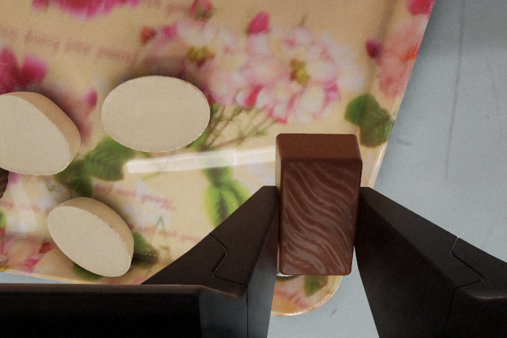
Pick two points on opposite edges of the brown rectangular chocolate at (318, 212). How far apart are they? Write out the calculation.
True size ≈ 3.7 cm
Opposite edges: (318, 133), (318, 275)
Apparent size = 275 − 133 = 142 px
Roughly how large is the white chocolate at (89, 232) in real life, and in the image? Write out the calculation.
True size ≈ 3.9 cm
Opposite edges: (57, 205), (129, 266)
Apparent size = √((129 − 57)² + (266 − 205)²) = 94 px
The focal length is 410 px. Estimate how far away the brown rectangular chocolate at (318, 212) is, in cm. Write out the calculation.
Distance from the camera = focal length × true size ÷ apparent size = 410 × 3.7 ÷ 142 = 10.7 cm
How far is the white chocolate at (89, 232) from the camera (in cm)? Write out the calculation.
Distance from the camera = focal length × true size ÷ apparent size = 410 × 3.9 ÷ 94 = 17.0 cm
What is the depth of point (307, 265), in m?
0.10
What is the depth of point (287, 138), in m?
0.10
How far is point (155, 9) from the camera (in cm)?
14.6
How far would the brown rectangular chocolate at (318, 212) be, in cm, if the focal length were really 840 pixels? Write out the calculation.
Distance from the camera = focal length × true size ÷ apparent size = 840 × 3.7 ÷ 142 = 21.9 cm
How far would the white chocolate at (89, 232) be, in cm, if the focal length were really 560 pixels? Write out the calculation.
Distance from the camera = focal length × true size ÷ apparent size = 560 × 3.9 ÷ 94 = 23.2 cm
